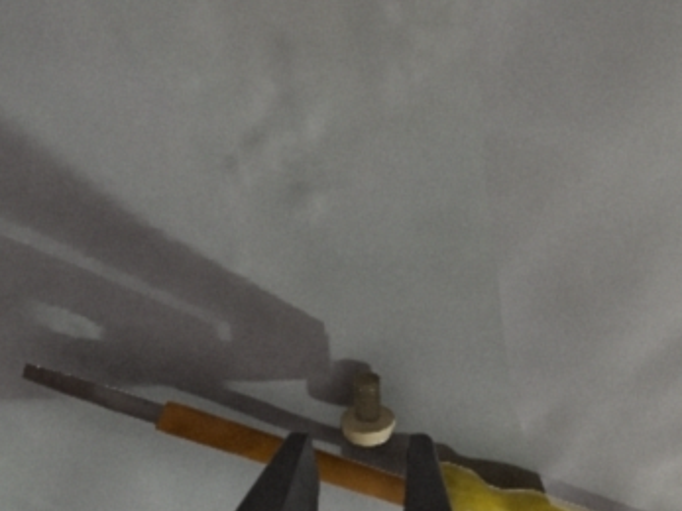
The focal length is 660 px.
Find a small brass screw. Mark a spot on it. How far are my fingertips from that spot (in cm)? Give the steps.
Where the fingertips would meet: at (362, 454), depth ≈ 10.9 cm
Small brass screw: at (368, 415), depth ≈ 12.0 cm
Ahead = object depth − fingertip depth = 12.0 − 10.9 = 1.1 cm
Right of the fingertips ≈ 0.0 cm
Down from the fingertips ≈ -0.5 cm
Distance = √(ahead² + right² + down²) = √(1.1² + 0.0² + (-0.5)²) = 1.2 cm
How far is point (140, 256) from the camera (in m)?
0.101
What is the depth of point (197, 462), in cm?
14.3
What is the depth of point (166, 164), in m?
0.090
